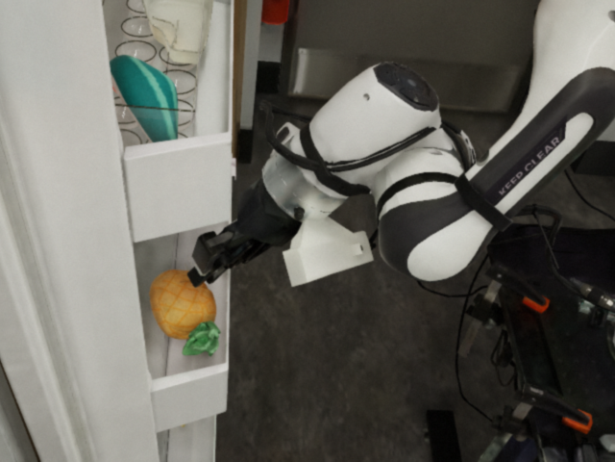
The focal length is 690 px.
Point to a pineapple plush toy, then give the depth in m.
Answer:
[173, 318], 0.843 m

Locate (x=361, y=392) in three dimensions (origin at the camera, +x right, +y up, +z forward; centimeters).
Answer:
(14.8, -44.1, 189.2)

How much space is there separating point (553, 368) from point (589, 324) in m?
0.12

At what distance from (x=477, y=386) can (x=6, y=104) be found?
1.72 metres

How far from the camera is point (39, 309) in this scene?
0.60m

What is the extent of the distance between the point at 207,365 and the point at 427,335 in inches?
50.35

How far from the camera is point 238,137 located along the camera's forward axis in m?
2.30

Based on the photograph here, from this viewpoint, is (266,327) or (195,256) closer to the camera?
(195,256)

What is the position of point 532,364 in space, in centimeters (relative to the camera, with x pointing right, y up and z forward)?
(34.1, -20.2, 105.6)

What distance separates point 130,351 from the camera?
684mm

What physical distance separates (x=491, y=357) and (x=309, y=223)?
2.140 ft

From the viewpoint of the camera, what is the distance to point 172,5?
80.0 cm

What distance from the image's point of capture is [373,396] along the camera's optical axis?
6.196ft

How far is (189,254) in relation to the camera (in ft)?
3.29

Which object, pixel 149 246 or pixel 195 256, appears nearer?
pixel 195 256

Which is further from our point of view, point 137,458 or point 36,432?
point 137,458

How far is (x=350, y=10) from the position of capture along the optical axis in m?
2.57

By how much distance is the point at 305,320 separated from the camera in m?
2.04
